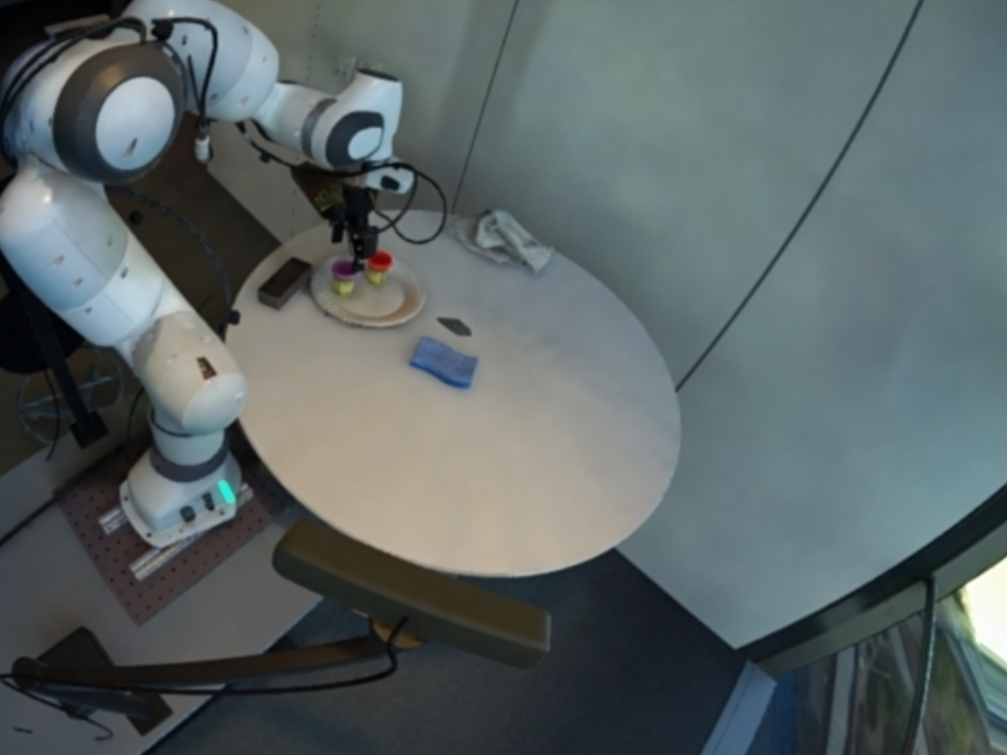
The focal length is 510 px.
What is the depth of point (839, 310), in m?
1.020
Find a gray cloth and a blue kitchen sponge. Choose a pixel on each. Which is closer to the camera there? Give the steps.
Gray cloth: at (505, 232), depth ≈ 116.7 cm
Blue kitchen sponge: at (453, 369), depth ≈ 87.8 cm
Depths: 87.8 < 116.7
Closer: blue kitchen sponge
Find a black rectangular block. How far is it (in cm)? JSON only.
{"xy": [284, 276], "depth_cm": 92.1}
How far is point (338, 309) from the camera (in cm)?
92.1
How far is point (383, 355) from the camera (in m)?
0.886
